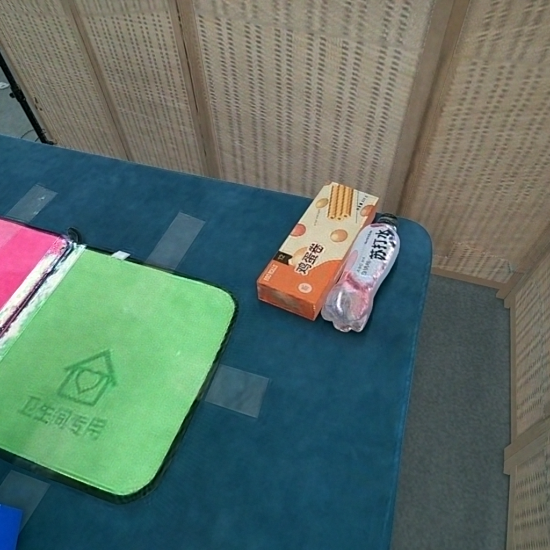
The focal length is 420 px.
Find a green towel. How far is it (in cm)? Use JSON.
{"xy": [90, 386], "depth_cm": 53.3}
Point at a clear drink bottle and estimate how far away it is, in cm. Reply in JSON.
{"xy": [369, 242], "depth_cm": 58.4}
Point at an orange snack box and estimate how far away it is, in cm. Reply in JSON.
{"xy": [323, 231], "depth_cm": 62.2}
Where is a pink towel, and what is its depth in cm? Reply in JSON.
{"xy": [24, 258], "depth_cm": 66.2}
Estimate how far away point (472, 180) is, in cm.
113.4
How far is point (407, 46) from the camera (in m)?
0.920
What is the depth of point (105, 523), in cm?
44.6
